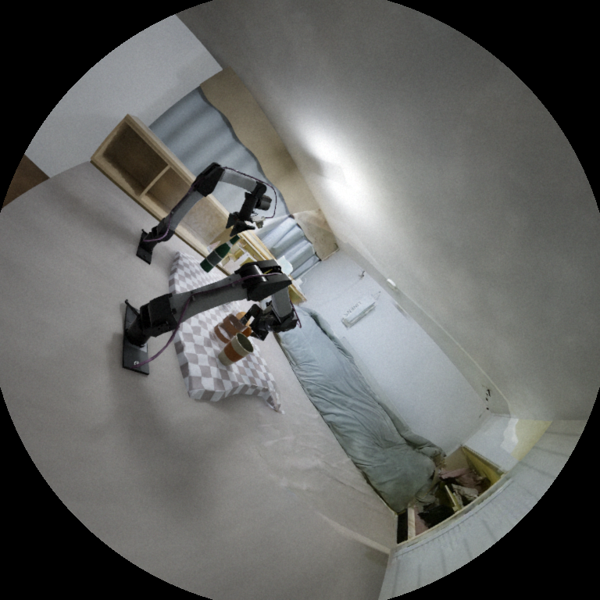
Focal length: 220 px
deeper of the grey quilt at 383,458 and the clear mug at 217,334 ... grey quilt
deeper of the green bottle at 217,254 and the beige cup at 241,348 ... green bottle
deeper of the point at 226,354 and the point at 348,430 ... point at 348,430
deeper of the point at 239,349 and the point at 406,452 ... point at 406,452
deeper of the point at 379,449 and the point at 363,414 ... point at 363,414
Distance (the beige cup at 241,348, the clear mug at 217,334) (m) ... 0.121
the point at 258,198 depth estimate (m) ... 0.910
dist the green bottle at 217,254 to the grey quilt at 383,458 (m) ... 1.556
